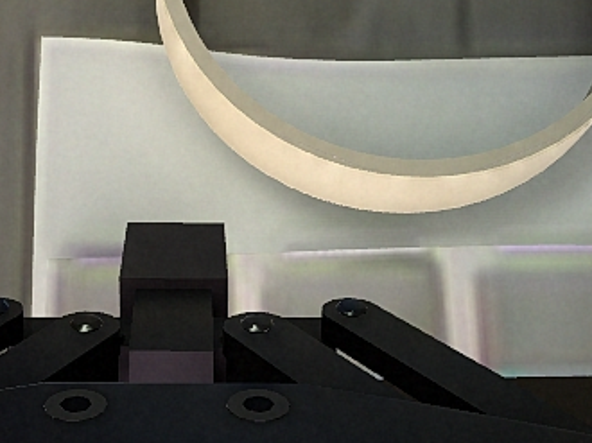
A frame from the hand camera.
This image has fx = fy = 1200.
I'm trying to figure out if the surface at x=87, y=399 or the surface at x=271, y=219 is closer to the camera. Which? -> the surface at x=87, y=399
Estimate how far from the lens the surface at x=487, y=434 is. Report lengths in cm. -> about 9.7 centimetres
What is the distance between the camera and the surface at x=282, y=298, in cm? -> about 19.8 centimetres
camera to the surface at x=207, y=101 distance pls
Report lengths in cm. -> about 19.4 centimetres
